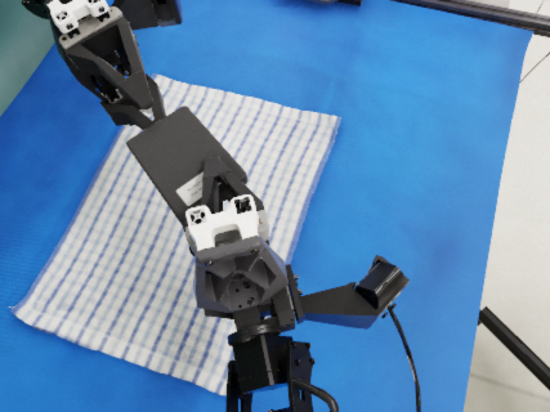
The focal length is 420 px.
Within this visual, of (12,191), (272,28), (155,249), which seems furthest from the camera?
(272,28)

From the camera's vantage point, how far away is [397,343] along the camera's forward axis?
1.449ft

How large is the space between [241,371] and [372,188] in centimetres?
30.4

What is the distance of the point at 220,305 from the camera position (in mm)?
296

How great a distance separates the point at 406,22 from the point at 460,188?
282mm

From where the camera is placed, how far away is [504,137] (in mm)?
545

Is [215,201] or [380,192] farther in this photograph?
[380,192]

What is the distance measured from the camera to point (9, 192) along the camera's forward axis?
1.777ft

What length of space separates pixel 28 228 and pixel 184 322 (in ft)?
0.774

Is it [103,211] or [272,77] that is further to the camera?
[272,77]

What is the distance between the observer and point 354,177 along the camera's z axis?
52.9 centimetres

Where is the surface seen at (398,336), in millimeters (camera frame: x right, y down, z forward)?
(132, 139, 445)

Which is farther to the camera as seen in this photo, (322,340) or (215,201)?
(322,340)

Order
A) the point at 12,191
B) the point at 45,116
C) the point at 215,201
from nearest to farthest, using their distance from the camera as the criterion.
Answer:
1. the point at 215,201
2. the point at 12,191
3. the point at 45,116

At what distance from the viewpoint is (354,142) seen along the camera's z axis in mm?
551

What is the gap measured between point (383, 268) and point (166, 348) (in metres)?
0.271

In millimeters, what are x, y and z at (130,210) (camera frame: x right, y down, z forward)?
(-179, 6, 520)

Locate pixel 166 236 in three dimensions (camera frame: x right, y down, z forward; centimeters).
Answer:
(-13.0, 3.6, 50.3)

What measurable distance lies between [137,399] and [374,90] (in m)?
0.483

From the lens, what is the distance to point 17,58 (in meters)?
0.618

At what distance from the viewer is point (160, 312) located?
46.4cm

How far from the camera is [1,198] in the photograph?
1.765ft

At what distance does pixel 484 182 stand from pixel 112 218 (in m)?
0.463
